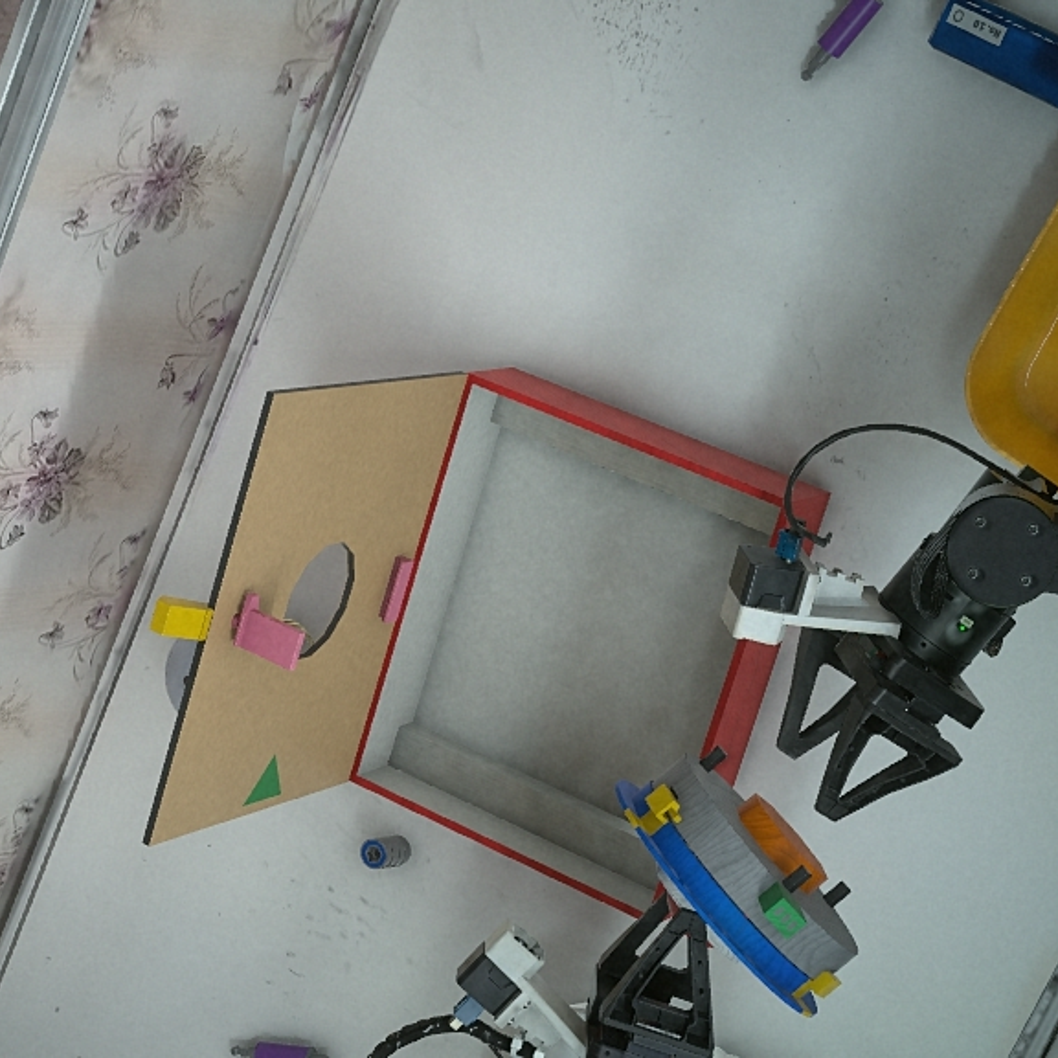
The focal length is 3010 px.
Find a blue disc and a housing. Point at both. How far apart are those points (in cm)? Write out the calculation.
Blue disc: pixel (774, 965), depth ≈ 169.8 cm
Housing: pixel (720, 831), depth ≈ 169.4 cm
Difference across the image ≈ 8.2 cm
Depth difference = 169.8 - 169.4 = 0.4 cm
Straight-line distance = sqrt(difference across the image^2 + depth difference^2) = sqrt(8.2^2 + 0.4^2) = 8.2 cm
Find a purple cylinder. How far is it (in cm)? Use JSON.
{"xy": [844, 30], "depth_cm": 190.5}
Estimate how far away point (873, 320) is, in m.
1.933
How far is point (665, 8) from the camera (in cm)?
198.4
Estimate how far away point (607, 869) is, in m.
2.039
